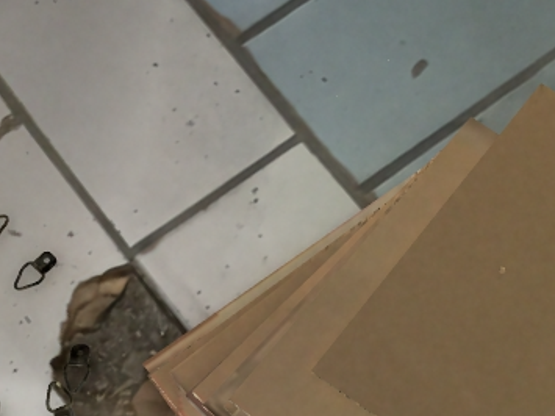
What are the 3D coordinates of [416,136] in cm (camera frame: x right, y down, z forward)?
(8.5, -4.3, 120.4)

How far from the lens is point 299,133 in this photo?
3.991 ft

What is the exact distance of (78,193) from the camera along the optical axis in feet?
4.001

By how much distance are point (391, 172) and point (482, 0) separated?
5.16 inches

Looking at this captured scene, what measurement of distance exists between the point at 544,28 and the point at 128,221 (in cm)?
28.3

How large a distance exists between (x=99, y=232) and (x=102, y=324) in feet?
0.192

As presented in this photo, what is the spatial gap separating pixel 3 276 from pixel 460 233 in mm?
292

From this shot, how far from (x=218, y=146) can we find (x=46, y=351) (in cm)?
16.6

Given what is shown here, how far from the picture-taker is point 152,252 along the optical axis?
1.195 m

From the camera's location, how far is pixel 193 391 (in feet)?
3.575

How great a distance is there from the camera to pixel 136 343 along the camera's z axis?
3.864 ft

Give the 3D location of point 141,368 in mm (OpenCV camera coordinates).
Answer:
(-81, 95, 1170)

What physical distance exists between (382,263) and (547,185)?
0.102 metres

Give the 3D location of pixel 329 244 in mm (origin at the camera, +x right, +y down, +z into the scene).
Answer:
(30, 22, 1164)

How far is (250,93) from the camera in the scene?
4.049 ft

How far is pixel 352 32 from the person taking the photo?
4.078 feet

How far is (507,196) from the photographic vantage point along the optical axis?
1.095 m

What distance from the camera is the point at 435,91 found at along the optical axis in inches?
47.88
